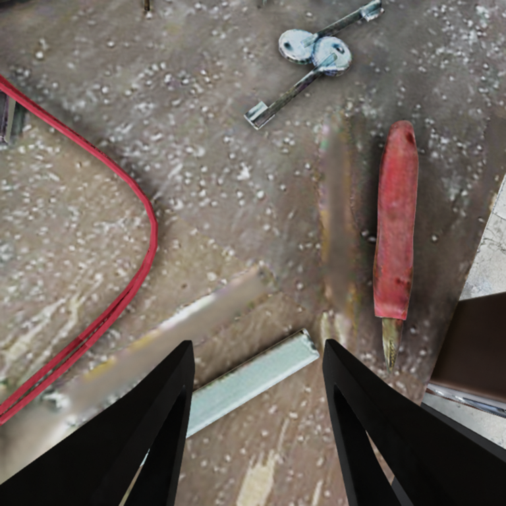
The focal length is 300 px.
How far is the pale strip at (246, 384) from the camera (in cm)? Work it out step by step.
Actual span ≈ 1.7 cm
Opposite edges: (236, 367), (254, 397)
Span in the image = √((254 − 236)² + (397 − 367)²) = 35 px
Depth = focal length × actual span ÷ span in the image = 300 × 1.7 ÷ 35 = 14.6 cm
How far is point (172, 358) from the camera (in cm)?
9.0
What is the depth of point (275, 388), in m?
0.153
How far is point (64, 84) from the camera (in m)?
0.173
